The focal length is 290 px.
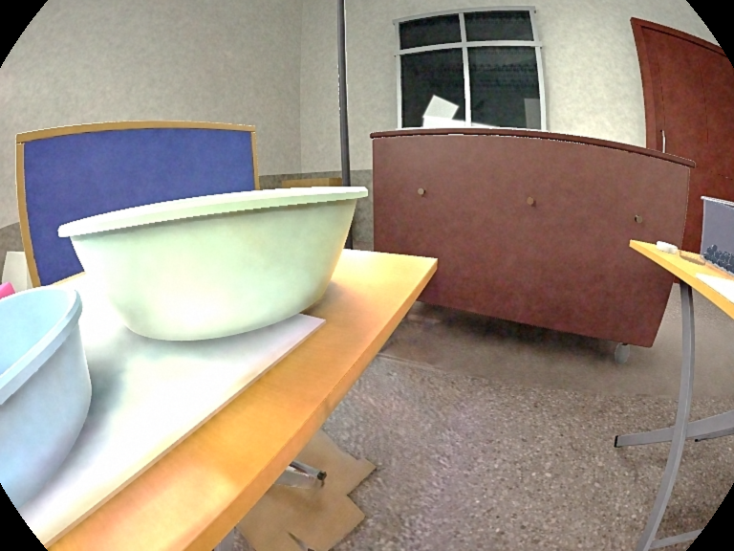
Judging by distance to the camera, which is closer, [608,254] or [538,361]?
[608,254]

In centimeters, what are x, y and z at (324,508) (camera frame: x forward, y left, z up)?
(46.2, 8.8, -48.2)

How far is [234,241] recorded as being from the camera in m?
0.157

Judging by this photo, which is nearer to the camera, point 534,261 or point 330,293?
point 330,293

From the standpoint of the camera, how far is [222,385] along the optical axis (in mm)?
147

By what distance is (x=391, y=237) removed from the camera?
109.4cm

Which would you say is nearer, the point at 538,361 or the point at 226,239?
the point at 226,239

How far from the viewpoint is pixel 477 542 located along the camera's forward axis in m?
0.358

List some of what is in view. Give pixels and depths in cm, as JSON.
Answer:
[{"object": "pale green basin", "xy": [190, 274], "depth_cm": 15.3}]

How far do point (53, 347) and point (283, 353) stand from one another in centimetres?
14.0

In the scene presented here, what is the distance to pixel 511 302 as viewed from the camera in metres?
0.910

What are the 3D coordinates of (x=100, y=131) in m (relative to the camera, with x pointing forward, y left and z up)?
(0.465, 0.699, 0.378)

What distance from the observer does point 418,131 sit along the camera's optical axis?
2.971ft

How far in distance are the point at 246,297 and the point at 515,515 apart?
0.653 meters

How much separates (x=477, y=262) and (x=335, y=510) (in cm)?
83.8

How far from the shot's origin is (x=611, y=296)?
0.706 metres

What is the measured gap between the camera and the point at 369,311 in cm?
24.8

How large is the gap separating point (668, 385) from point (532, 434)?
63.6 cm
